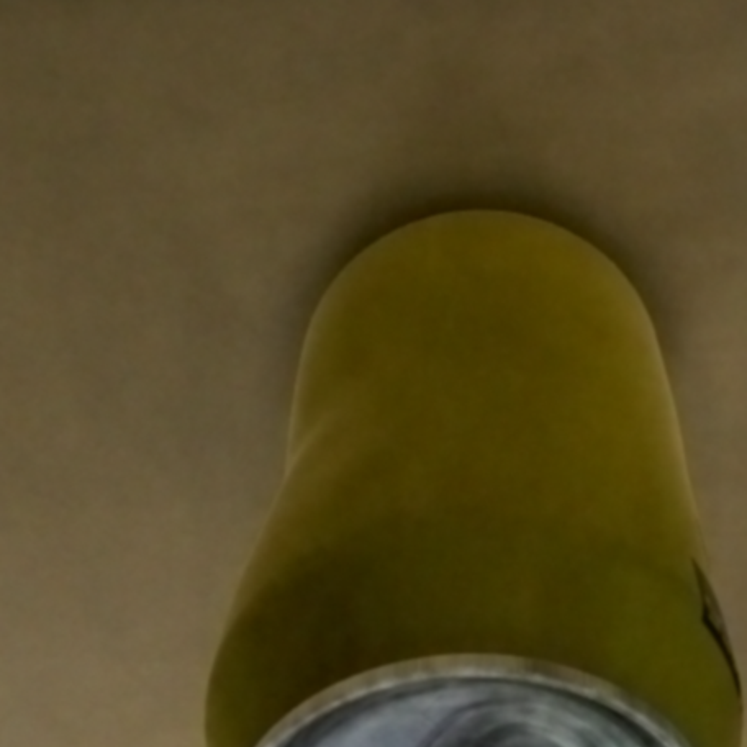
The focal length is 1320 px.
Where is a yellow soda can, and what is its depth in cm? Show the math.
Position in the image: (485, 448)
Edges: (214, 657), (714, 578)
Span in the image = √((714 - 214)² + (657 - 578)²) = 506 px
Actual span ≈ 5.8 cm
Distance from the camera = focal length · actual span / span in the image = 1320 · 5.8 / 506 = 15.1 cm
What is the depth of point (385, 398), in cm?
17.6
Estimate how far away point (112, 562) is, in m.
0.275
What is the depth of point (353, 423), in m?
0.175
